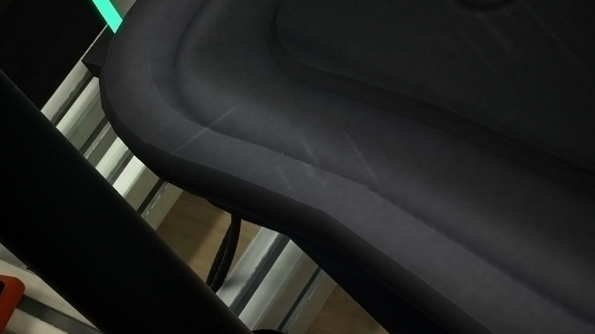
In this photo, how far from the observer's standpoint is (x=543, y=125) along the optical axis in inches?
16.25

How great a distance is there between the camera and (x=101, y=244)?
19.47 inches

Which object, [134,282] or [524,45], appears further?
[134,282]

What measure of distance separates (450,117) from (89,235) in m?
0.145

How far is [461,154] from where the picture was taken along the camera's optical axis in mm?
428

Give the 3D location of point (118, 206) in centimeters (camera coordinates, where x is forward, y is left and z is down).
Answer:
(50.3, 6.8, 1.5)

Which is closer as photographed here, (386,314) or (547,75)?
(547,75)

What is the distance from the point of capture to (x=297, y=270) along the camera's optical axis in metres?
0.690

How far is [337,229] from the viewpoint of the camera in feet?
1.390

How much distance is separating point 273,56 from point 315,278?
24.0cm

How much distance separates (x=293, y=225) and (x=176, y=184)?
61mm

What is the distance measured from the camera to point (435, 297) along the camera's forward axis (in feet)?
1.285

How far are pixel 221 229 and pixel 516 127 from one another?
38.6cm

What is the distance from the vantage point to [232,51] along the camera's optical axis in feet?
1.659

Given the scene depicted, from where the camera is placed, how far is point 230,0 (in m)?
0.525

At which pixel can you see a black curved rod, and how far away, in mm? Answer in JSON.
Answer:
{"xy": [229, 251], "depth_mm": 690}

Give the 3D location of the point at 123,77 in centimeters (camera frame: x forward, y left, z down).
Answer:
(51.1, 6.7, -3.4)

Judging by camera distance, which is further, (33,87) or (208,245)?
(33,87)
